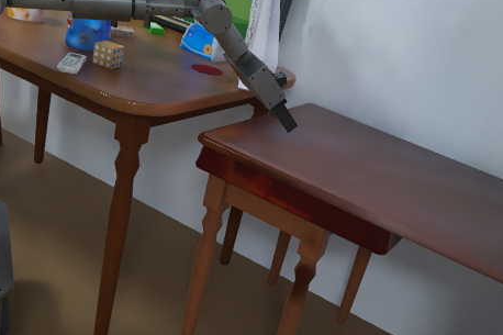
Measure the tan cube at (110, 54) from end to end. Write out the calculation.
Actual size ≈ 7.3 cm
Opposite edges: (93, 52), (122, 57)
Size in the image = √((122 - 93)² + (57 - 52)²) = 29 px
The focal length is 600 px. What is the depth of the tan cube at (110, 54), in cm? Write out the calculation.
Distance = focal length × actual size / size in the image = 600 × 7.3 / 29 = 151.0 cm
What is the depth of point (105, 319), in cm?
168.4
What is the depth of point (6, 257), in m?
1.51
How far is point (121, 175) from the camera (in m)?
1.51
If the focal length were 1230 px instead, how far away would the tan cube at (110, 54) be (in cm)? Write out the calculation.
Distance = focal length × actual size / size in the image = 1230 × 7.3 / 29 = 309.6 cm
